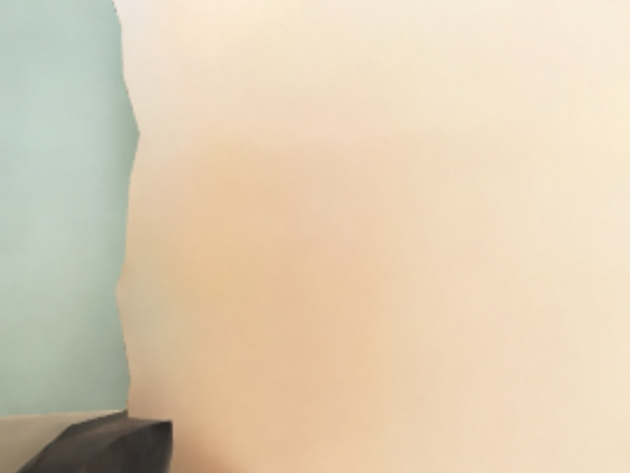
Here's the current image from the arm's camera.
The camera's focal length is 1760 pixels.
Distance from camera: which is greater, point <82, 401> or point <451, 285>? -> Point <82, 401> is farther.
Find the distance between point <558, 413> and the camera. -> It's about 0.147 m away.
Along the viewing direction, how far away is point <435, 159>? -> 0.161 m.
